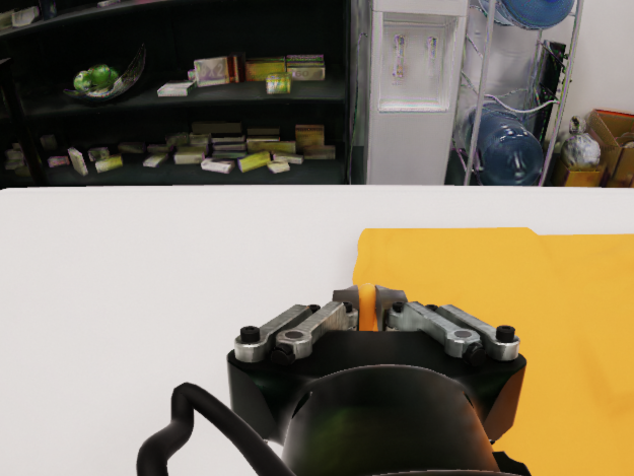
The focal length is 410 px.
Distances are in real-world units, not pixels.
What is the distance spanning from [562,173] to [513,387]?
1.797 metres

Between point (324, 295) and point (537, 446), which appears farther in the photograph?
point (324, 295)

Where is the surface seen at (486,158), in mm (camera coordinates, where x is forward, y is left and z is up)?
(1424, -628, 287)

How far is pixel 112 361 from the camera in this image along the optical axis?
0.227 m

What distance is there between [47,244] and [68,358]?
13.3cm

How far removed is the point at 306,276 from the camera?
28.0 cm

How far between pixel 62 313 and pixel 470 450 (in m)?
0.282

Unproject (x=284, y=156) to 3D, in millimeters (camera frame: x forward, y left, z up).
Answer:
(1727, 139, 343)

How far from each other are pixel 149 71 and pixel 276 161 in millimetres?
753

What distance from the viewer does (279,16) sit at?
1.519 m

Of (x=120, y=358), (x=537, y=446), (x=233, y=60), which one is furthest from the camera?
(x=233, y=60)

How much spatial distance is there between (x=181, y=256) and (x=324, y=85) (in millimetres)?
1289

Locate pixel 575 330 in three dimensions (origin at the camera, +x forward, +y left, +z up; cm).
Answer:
(20.9, -15.2, -5.8)

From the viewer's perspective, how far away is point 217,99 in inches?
54.63

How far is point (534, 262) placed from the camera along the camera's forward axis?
255 millimetres

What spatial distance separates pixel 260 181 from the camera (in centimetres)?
163.9

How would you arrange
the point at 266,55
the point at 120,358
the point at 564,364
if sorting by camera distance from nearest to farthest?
the point at 564,364 → the point at 120,358 → the point at 266,55

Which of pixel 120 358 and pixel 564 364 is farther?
pixel 120 358

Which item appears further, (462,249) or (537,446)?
(462,249)

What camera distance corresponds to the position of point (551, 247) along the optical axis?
271 mm

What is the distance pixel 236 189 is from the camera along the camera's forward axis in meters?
0.361

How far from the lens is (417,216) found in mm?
324

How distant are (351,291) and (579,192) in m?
0.285
